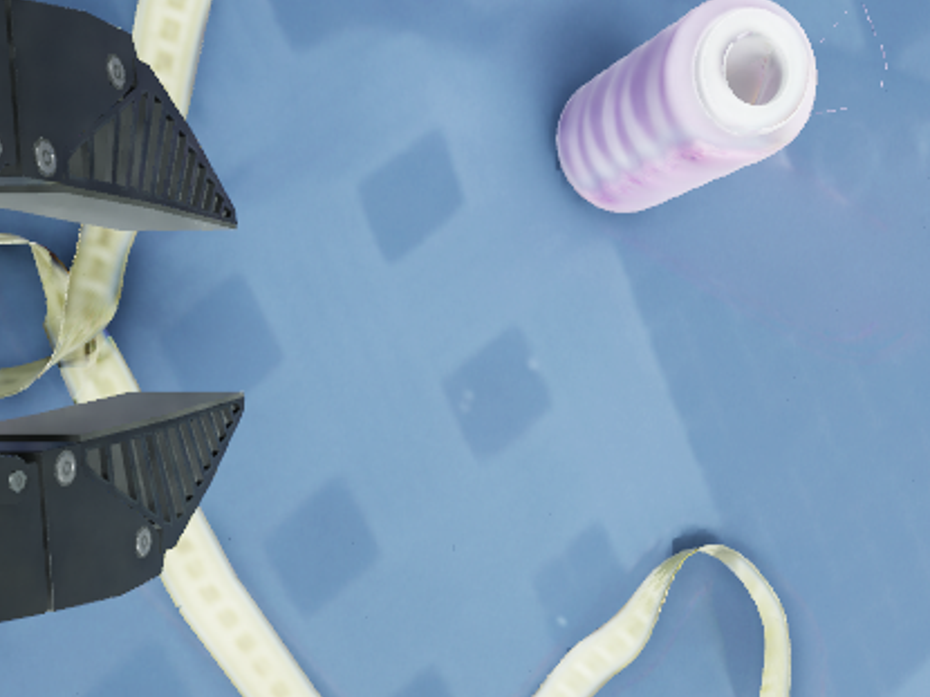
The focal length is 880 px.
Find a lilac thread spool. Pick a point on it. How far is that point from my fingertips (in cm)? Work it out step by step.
Where the fingertips would meet: pixel (183, 311), depth ≈ 20.0 cm
Lilac thread spool: pixel (733, 110), depth ≈ 21.1 cm
Ahead = object depth - fingertip depth = 21.1 - 20.0 = 1.1 cm
Right of the fingertips ≈ 12.7 cm
Down from the fingertips ≈ -4.9 cm
Distance = √(ahead² + right² + down²) = √(1.1² + 12.7² + (-4.9)²) = 13.7 cm
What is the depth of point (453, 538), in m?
0.315
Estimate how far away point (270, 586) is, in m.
0.301
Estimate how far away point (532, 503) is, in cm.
32.1
